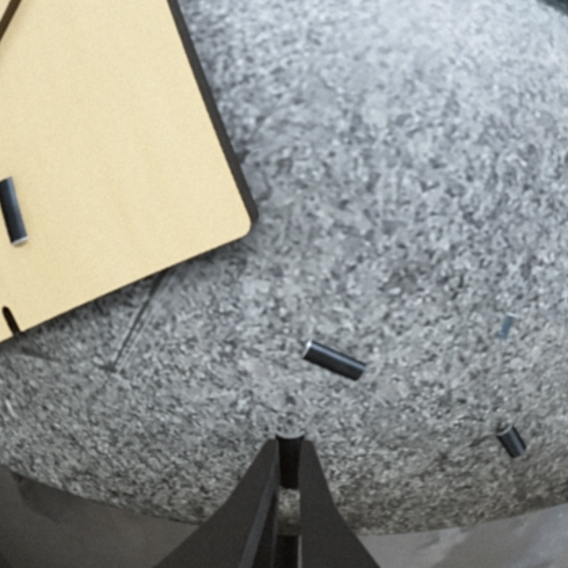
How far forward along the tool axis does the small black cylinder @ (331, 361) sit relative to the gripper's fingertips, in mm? 38 mm.
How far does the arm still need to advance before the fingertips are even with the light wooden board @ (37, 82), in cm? 3.7 cm.
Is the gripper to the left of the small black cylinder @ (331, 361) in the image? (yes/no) Yes.
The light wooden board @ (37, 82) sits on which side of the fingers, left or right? Left.
